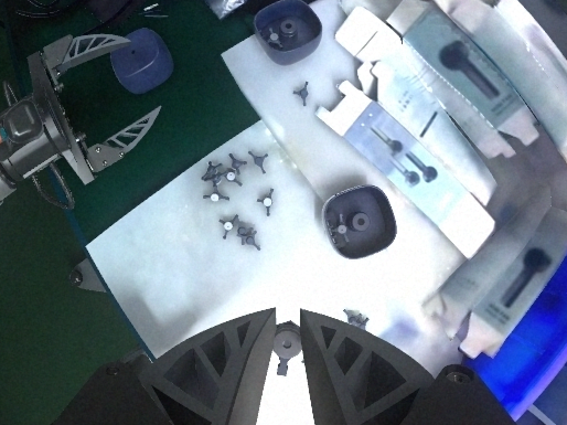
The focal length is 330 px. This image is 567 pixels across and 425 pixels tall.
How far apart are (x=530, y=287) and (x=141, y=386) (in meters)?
0.453

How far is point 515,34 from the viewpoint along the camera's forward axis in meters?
0.315

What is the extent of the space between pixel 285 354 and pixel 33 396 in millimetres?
1898

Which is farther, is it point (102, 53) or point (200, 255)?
point (200, 255)

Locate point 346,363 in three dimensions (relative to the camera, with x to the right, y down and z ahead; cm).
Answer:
(1.7, 4.1, 8.4)

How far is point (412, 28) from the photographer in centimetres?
39.2

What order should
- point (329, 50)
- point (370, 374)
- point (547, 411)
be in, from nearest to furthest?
1. point (370, 374)
2. point (547, 411)
3. point (329, 50)

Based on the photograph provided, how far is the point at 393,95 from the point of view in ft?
1.432

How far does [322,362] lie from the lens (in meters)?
0.069

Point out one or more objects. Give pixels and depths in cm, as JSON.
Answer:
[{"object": "flat carton", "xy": [403, 161], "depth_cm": 43.4}, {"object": "flattened carton", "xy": [501, 32], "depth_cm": 31.9}]

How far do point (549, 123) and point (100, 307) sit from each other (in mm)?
1495

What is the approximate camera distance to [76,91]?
468mm

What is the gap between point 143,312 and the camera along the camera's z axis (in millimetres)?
455

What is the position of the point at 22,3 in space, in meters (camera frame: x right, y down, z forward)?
(-0.581, -0.460, 0.478)

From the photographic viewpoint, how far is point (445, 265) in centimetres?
45.0

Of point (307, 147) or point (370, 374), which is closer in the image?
point (370, 374)

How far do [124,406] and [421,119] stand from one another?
478 mm

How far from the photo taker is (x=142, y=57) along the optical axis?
410 mm
